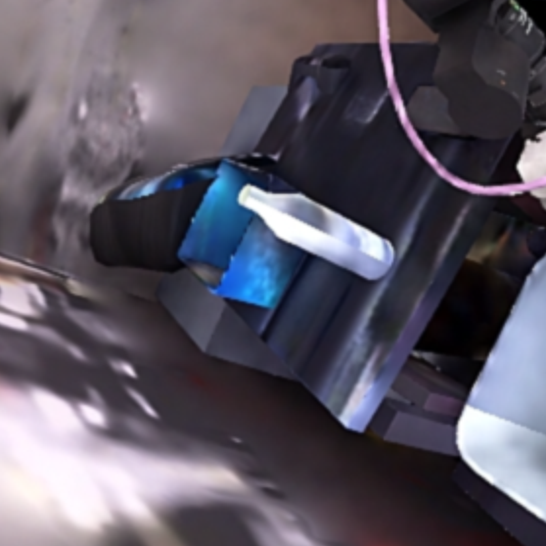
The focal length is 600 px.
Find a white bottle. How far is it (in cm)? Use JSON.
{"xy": [337, 241], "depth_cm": 69.6}
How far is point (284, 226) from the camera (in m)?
0.662
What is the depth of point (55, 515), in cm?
57.0
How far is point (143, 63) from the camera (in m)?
1.411
